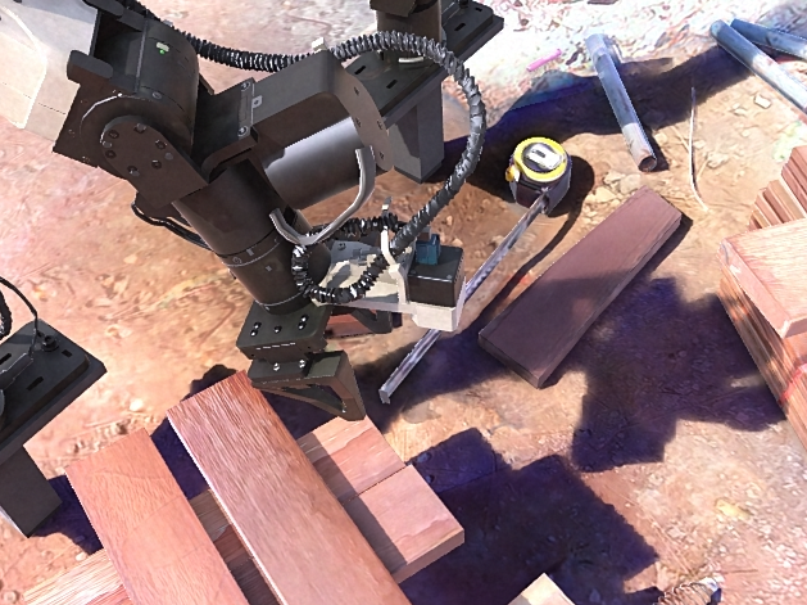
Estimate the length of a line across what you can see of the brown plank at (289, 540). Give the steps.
Actual size ≈ 6.5 cm
Edge pixels: (257, 561), (342, 507)
Apparent size = √((342 - 257)² + (561 - 507)²) = 101 px
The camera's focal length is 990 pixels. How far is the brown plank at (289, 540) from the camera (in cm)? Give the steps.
Depth = focal length · actual size / apparent size = 990 · 6.5 / 101 = 63.7 cm
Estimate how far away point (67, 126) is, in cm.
50.3
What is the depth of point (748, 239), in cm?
55.3
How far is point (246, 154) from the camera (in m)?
0.55
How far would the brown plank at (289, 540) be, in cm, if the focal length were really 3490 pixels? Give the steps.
Depth = focal length · actual size / apparent size = 3490 · 6.5 / 101 = 224.6 cm
